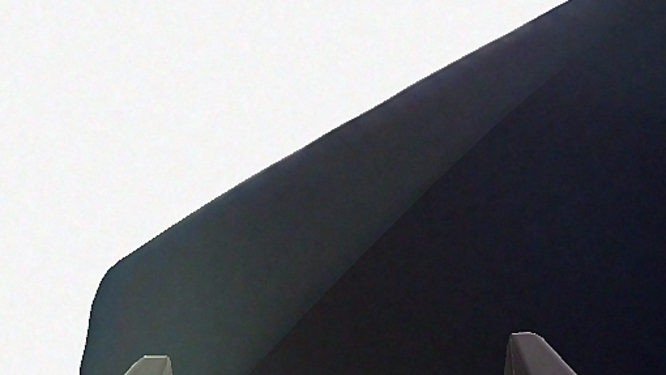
Pixel [213, 289] is how far from the camera, in millimeters? Answer in a sentence.
The distance between the lens and pixel [213, 289] is 229 millimetres.
How far is it from pixel [115, 366] over to pixel [213, 289], in millimeters? Answer in a sentence.
The distance from pixel [115, 366] to pixel [213, 289] is 25 millimetres.
Kindly provide the distance between pixel [415, 288] and pixel [529, 153]. (in millimeters) Answer in a sentence.
The vector from pixel [415, 288] to pixel [529, 153] has a length of 40 millimetres.
I'd like the distance from the camera to pixel [415, 288]. (in millimeters) Answer in a sentence.
Looking through the camera, pixel [415, 288] is about 220 millimetres away.
What depth does the camera see pixel [529, 153] at, in millimeters? Answer in a sentence.
From the viewpoint of this photo, pixel [529, 153] is 233 millimetres away.
If I drew a straight line from pixel [594, 295] to pixel [546, 312], how long would it be, in millimeters? Answer in a sentence.
Going straight from pixel [594, 295] to pixel [546, 312] covers 10 millimetres.
